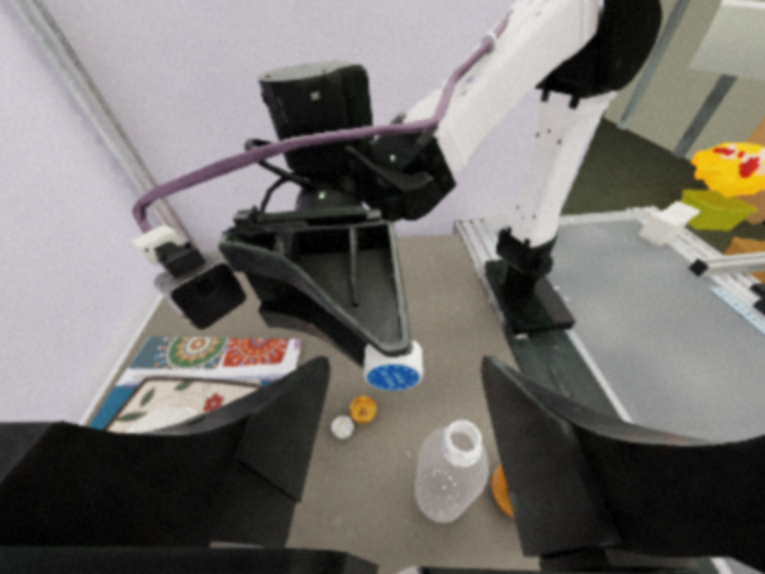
Camera distance of the spot at pixel (x=439, y=345)? 21.3 in
Work out how far the gripper fingertips are from the spot at pixel (x=338, y=461). 13.4 in
In this image, how far are the gripper's fingertips from the spot at pixel (x=532, y=199)? 14.9 in
How much do the fingers need to go left or right to get in line with the spot at pixel (x=439, y=345)? 2.9 in right
